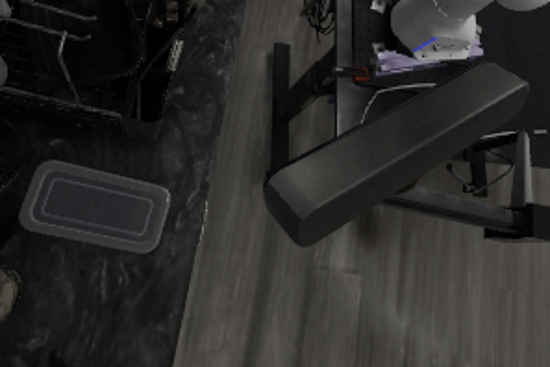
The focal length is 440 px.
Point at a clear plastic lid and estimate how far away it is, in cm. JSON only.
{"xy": [128, 208], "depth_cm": 80.4}
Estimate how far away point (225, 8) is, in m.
0.952
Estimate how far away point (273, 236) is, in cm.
177.0
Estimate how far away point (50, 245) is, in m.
0.753
